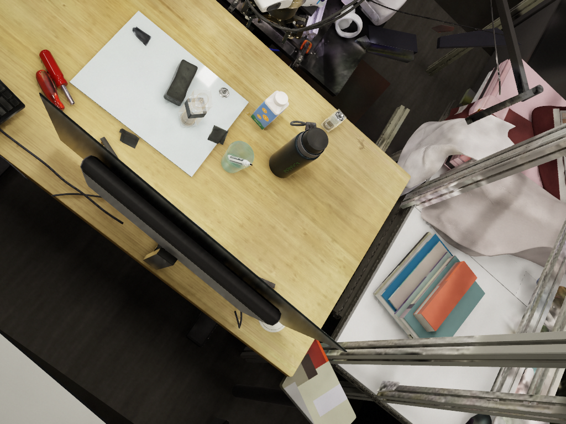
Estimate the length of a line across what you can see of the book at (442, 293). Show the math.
Physical span: about 8.0 cm
Edge pixels: (435, 287), (456, 305)
Apparent span = sqrt((456 - 435)^2 + (305 - 287)^2) = 28 px
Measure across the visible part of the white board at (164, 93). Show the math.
Physical span: about 36.1 cm
Edge pixels: (104, 46), (211, 130)
Apparent span = sqrt((211 - 104)^2 + (130 - 46)^2) = 136 px
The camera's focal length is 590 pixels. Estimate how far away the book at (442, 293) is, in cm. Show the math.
Distance from the camera = focal length * physical span / apparent span = 590 * 8.0 / 28 = 168.6 cm
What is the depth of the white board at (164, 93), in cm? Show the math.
Distance from the camera = focal length * physical span / apparent span = 590 * 36.1 / 136 = 156.6 cm
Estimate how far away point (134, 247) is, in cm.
149.5
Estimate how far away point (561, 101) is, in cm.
214.6
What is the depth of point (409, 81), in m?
3.005
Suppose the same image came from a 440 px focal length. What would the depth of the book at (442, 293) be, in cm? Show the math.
Distance from the camera = focal length * physical span / apparent span = 440 * 8.0 / 28 = 125.7 cm
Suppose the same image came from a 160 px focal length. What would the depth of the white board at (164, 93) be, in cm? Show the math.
Distance from the camera = focal length * physical span / apparent span = 160 * 36.1 / 136 = 42.5 cm
